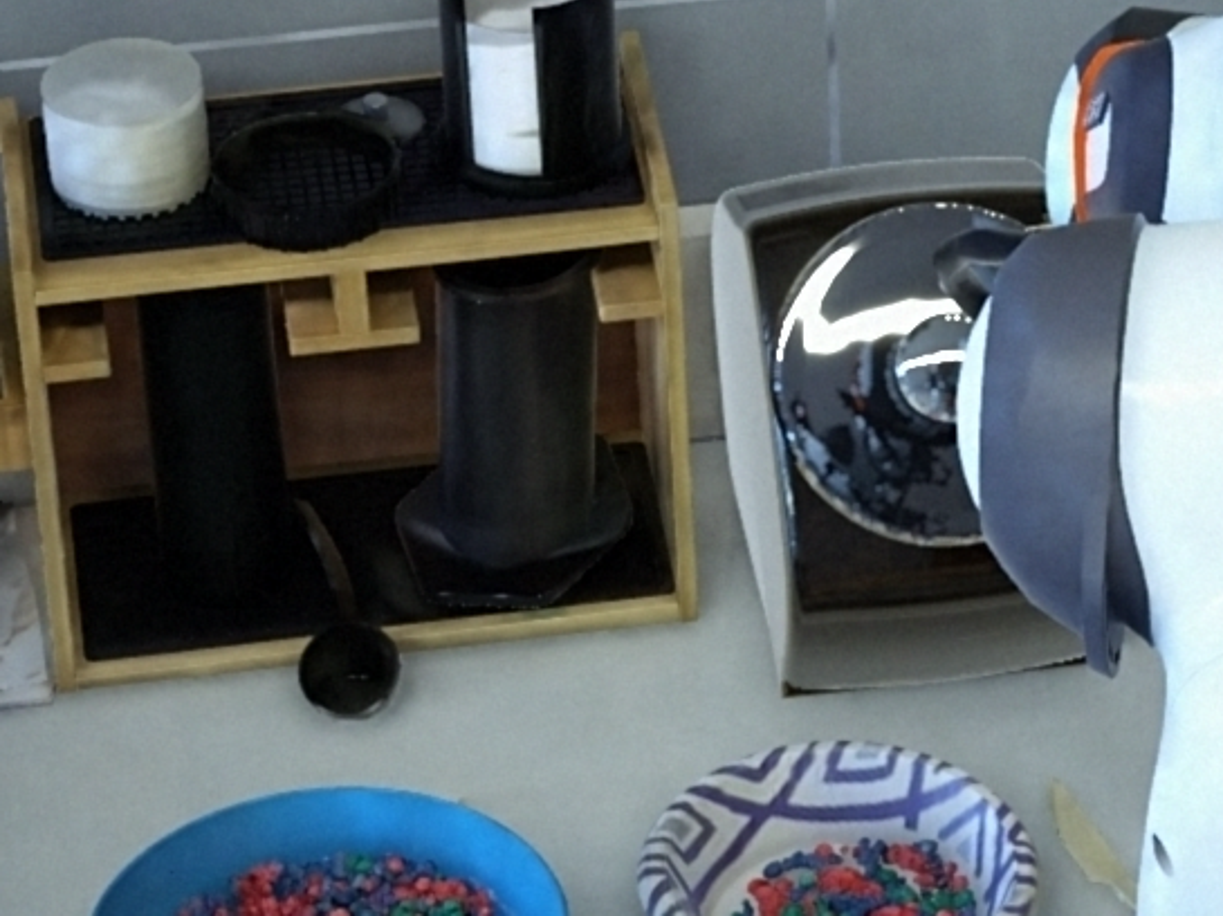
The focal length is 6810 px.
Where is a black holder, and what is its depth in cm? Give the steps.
Position in the image: (521, 93)
Edge pixels: (442, 61), (617, 61)
Size in pixels = 617 - 442 = 175 px
Actual size: about 6.7 cm
Depth = focal length * actual size / size in pixels = 6810 * 6.7 / 175 = 260.7 cm
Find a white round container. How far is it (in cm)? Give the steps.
Position in the image: (140, 108)
Edge pixels: (117, 38), (134, 215)
Size in pixels = sqrt((134 - 117)^2 + (215 - 38)^2) = 178 px
Actual size: about 7.2 cm
Depth = focal length * actual size / size in pixels = 6810 * 7.2 / 178 = 275.5 cm
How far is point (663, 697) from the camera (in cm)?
266.3
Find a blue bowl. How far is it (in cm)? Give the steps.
Position in the image: (221, 845)
Edge pixels: (146, 850), (533, 850)
Size in pixels = 533 - 146 = 387 px
Actual size: about 14.2 cm
Depth = focal length * actual size / size in pixels = 6810 * 14.2 / 387 = 249.9 cm
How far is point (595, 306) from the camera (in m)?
2.660
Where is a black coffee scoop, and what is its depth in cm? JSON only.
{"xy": [364, 658], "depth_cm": 267.5}
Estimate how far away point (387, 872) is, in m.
2.502
